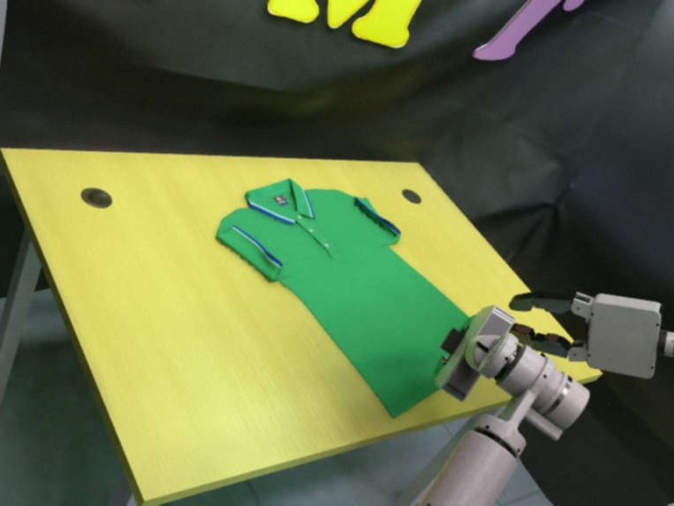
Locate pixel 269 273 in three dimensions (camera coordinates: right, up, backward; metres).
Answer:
(-0.134, -0.041, -1.484)

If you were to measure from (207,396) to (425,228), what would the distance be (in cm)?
89.4

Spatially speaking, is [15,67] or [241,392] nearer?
[241,392]

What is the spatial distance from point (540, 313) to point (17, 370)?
135.9 cm

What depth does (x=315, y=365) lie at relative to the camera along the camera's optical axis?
1.369m

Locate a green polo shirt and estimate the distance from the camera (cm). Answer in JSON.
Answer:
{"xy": [319, 248], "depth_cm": 164.6}

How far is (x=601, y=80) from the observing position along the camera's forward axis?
2.056 metres

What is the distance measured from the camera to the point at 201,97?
1664 mm

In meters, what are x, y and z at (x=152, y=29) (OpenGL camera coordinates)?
(-0.363, 0.439, -1.455)

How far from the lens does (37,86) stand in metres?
1.514

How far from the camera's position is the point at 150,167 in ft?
5.227

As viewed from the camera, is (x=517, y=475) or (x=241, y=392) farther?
(x=517, y=475)

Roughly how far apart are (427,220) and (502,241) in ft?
1.602

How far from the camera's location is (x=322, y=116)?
191.0 centimetres

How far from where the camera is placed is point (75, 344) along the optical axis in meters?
1.181

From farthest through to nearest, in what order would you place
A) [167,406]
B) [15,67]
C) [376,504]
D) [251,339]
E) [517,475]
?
[517,475], [376,504], [15,67], [251,339], [167,406]

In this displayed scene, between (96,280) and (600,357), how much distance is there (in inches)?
39.20

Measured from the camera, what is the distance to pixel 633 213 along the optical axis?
201.4 centimetres
